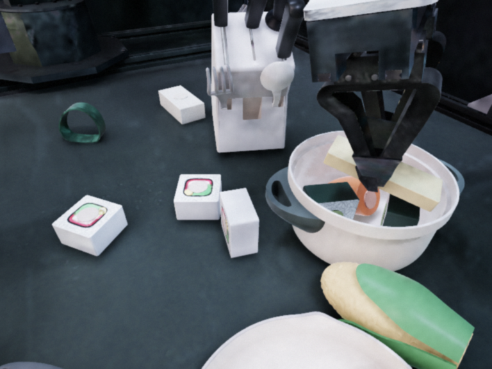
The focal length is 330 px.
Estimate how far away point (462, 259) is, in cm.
24.6
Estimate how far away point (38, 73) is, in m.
0.458
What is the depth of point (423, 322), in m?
0.163
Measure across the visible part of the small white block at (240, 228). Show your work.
True size ≈ 5.0 cm
Endpoints: (233, 189), (246, 254)
Size in the image = sqrt((246 - 233)^2 + (254 - 189)^2) = 66 px
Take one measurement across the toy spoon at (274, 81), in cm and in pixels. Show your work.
True size ≈ 2.5 cm
Endpoints: (261, 74), (285, 87)
Size in the image = sqrt((285 - 261)^2 + (87 - 74)^2) = 27 px
